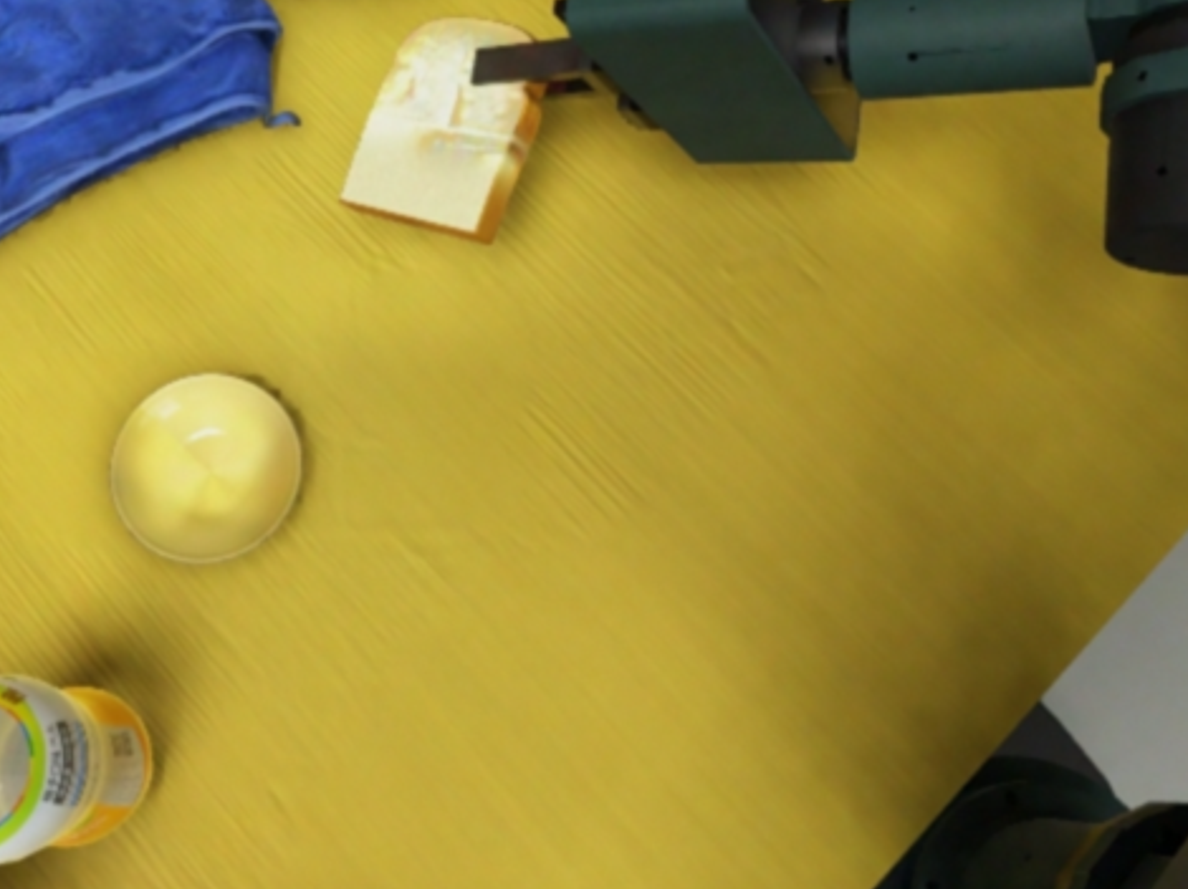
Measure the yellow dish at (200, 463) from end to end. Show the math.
Physical size ≈ 9.7 cm
Edge pixels: (108, 468), (303, 468)
Size in pixels = 303 - 108 = 195 px
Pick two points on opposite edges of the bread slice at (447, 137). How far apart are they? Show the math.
Physical size ≈ 10.5 cm
Edge pixels: (414, 226), (491, 20)
Size in pixels = sqrt((491 - 414)^2 + (226 - 20)^2) = 220 px
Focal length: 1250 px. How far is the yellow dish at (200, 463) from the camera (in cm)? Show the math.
Distance = focal length * physical size / size in pixels = 1250 * 9.7 / 195 = 62.2 cm
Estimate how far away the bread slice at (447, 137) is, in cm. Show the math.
Distance = focal length * physical size / size in pixels = 1250 * 10.5 / 220 = 59.7 cm
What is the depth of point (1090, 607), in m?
0.620
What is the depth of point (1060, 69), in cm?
44.6
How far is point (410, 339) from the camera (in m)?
0.671
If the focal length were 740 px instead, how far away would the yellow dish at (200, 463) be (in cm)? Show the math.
Distance = focal length * physical size / size in pixels = 740 * 9.7 / 195 = 36.8 cm
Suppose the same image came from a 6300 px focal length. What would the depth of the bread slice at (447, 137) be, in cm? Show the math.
Distance = focal length * physical size / size in pixels = 6300 * 10.5 / 220 = 300.7 cm
